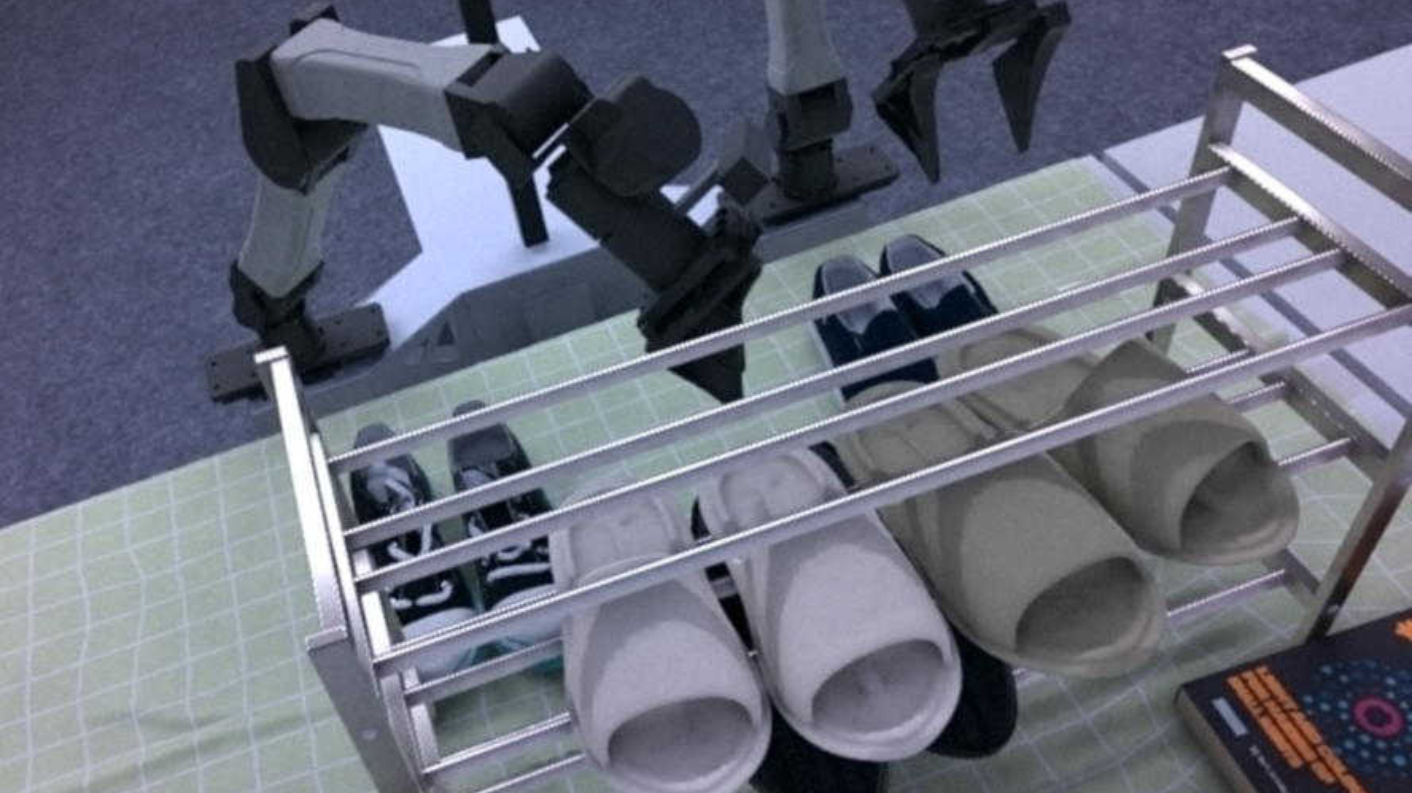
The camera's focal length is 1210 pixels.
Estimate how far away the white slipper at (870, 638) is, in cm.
69.1
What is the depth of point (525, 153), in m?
0.80
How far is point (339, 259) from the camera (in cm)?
272.2
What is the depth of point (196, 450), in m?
2.36
